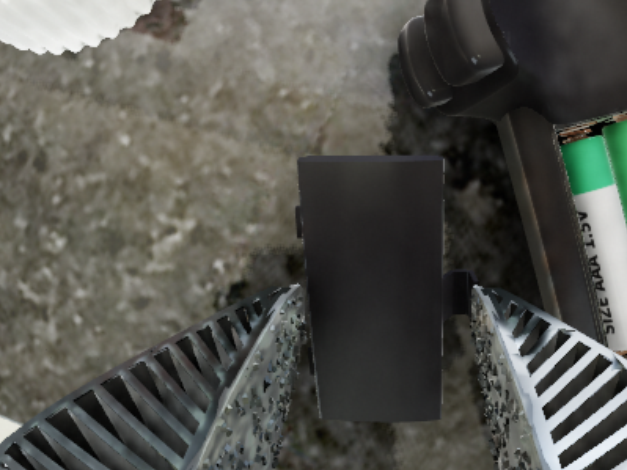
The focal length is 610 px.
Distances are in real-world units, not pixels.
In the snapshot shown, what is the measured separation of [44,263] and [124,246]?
22mm

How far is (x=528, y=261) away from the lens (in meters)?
0.14

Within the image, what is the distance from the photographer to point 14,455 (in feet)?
0.22

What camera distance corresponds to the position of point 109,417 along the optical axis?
7.6 centimetres

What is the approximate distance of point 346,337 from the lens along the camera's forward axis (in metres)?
0.10

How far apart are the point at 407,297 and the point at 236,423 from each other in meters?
0.04

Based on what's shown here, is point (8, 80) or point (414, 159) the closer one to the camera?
point (414, 159)

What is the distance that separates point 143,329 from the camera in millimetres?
142

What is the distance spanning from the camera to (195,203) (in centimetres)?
14.1

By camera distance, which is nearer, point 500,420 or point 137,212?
point 500,420

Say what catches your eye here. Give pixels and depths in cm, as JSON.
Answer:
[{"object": "black battery cover", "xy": [368, 354], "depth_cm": 10.0}]

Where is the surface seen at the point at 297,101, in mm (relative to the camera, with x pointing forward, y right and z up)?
(140, -4, 31)

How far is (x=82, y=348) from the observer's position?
14.3 cm

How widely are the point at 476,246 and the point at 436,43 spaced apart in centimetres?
5.3

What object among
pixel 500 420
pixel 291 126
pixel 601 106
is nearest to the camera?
pixel 500 420

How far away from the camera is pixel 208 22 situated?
140 millimetres

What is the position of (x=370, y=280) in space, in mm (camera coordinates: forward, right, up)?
(94, 9, -7)
